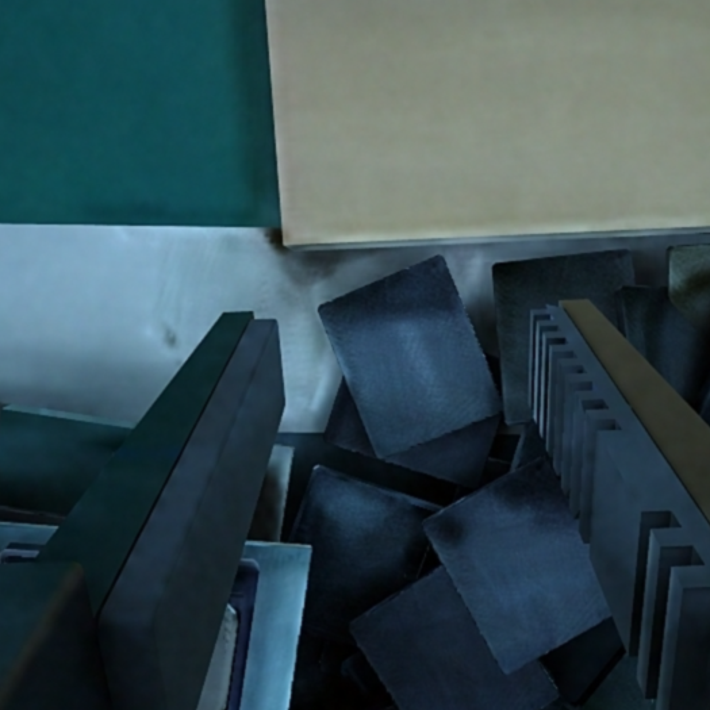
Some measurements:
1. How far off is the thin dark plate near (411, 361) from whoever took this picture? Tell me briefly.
Looks like 14.7 cm.
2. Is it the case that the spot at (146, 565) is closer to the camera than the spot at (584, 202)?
yes
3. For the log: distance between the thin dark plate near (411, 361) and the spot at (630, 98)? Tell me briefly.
It's about 6.1 cm.
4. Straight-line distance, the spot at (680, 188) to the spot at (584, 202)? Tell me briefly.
About 1.7 cm, straight-line.
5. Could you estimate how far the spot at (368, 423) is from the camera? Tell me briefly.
14.8 cm or so.
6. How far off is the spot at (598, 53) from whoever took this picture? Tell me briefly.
13.7 cm, roughly.
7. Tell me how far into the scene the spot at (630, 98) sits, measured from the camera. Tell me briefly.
Close to 13.7 cm.
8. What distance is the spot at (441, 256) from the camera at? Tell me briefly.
Close to 14.7 cm.
